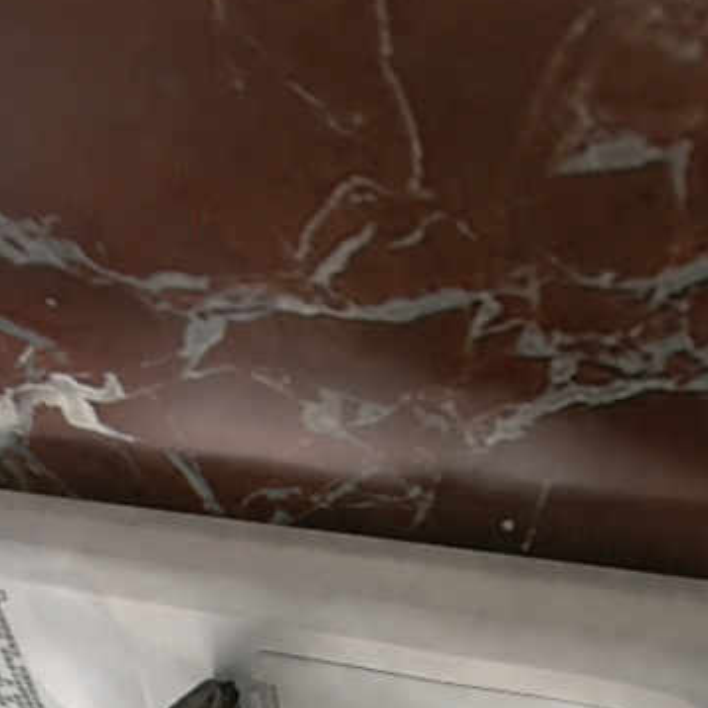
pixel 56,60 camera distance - 3.9 inches
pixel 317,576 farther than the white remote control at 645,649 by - 0.9 inches
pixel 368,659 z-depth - 3.2 inches
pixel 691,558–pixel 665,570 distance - 0.2 inches
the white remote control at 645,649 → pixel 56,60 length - 4.5 inches
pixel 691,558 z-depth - 3.2 inches
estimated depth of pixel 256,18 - 3.4 inches
